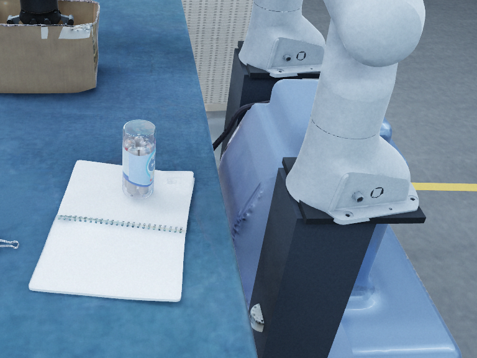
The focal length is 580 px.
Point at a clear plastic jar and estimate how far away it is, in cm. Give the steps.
Position in the image: (135, 169)
Edge pixels: (122, 169), (154, 169)
Span in the image = 154 - 122 = 32 px
Real span ~ 5.2 cm
Distance = focal length * real span / span in the image = 580 * 5.2 / 32 = 94.2 cm
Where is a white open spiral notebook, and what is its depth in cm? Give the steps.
Position in the image: (104, 257)
Edge pixels: (52, 224), (185, 238)
Span in the image = sqrt((185 - 52)**2 + (238 - 224)**2) = 134 px
Real span ~ 20.9 cm
Distance = focal length * real span / span in the image = 580 * 20.9 / 134 = 90.5 cm
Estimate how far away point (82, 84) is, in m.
1.235
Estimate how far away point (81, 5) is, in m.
1.256
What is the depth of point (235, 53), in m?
1.454
